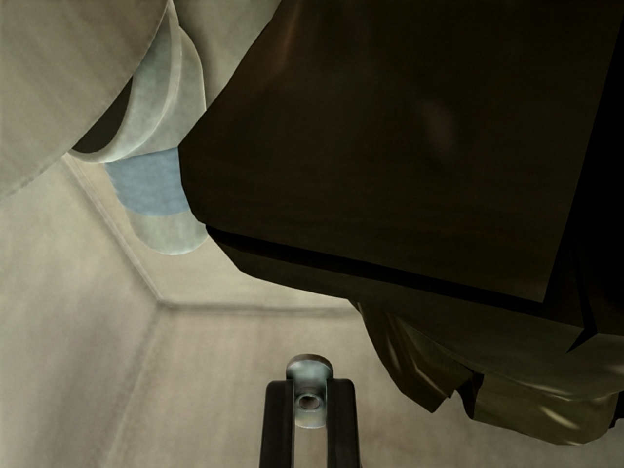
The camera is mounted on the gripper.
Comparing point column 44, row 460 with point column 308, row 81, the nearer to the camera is point column 308, row 81.
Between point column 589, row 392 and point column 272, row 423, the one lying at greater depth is point column 272, row 423.
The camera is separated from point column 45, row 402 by 197 mm.
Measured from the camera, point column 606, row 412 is 104 mm away.
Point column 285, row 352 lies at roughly 265 mm from the camera.
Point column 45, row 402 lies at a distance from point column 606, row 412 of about 204 mm.
